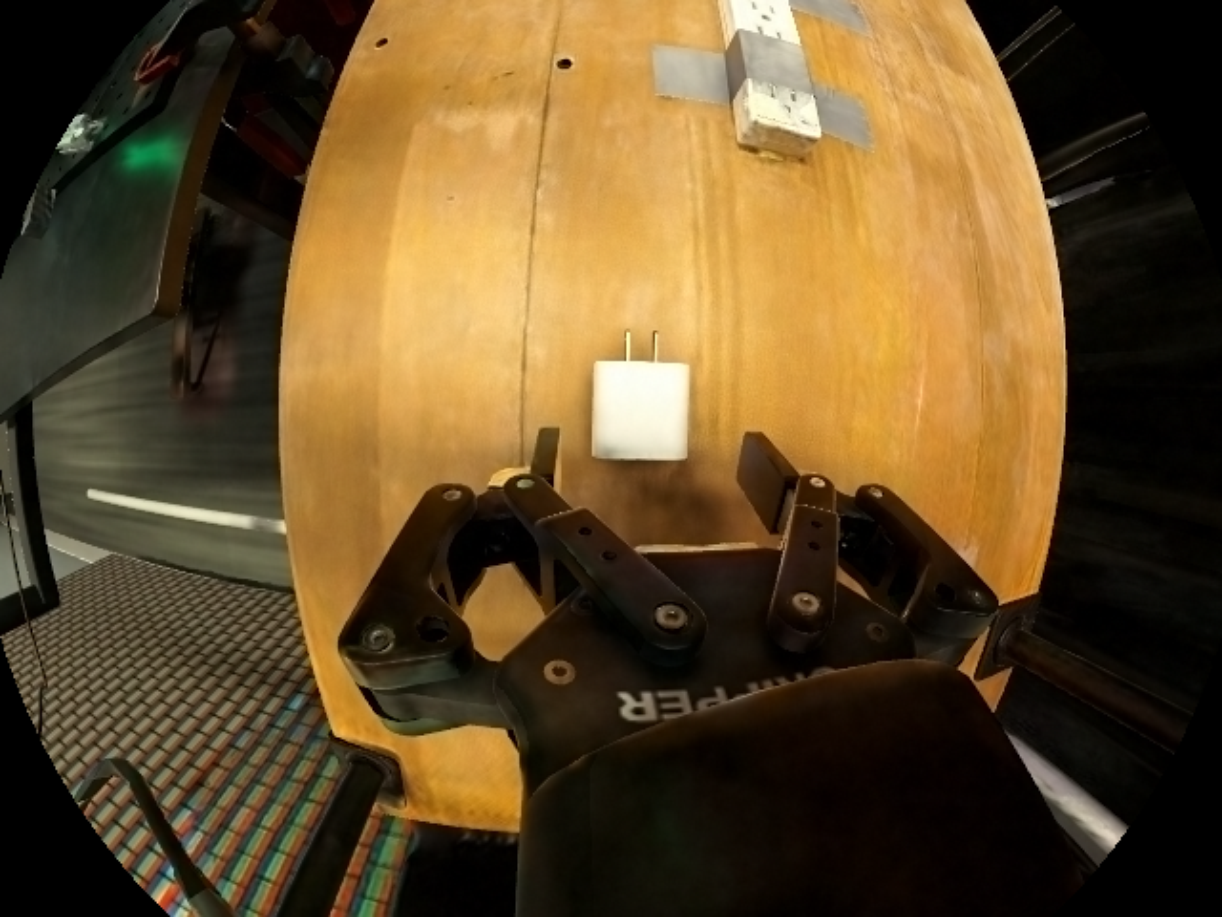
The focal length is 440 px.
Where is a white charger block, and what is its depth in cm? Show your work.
Pixel: (627, 421)
Opposite edges: (593, 393), (688, 396)
Apparent size = √((688 - 593)² + (396 - 393)²) = 95 px
Physical size ≈ 4.1 cm
Depth = focal length × physical size / apparent size = 440 × 4.1 / 95 = 19.0 cm
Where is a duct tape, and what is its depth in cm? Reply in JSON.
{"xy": [709, 85], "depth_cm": 18.9}
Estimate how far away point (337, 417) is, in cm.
19.8
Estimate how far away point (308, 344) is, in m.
0.19
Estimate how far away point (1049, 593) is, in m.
0.27
